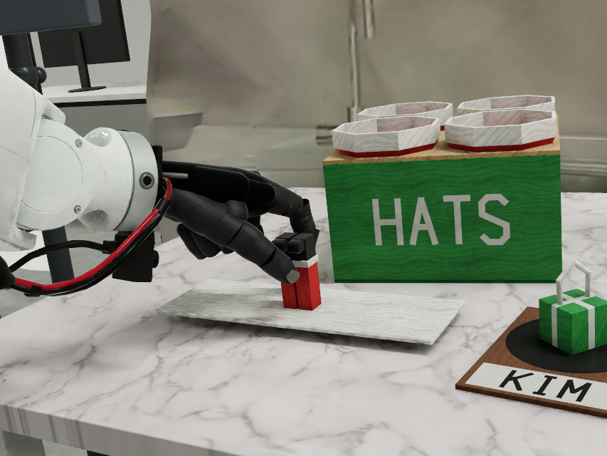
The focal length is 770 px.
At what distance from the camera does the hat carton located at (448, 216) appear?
I'd estimate 29.0 in.

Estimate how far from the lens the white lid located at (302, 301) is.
Looks like 27.3 in.

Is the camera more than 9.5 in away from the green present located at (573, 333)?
yes

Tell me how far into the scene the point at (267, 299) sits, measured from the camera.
Roughly 28.8 in from the viewpoint.

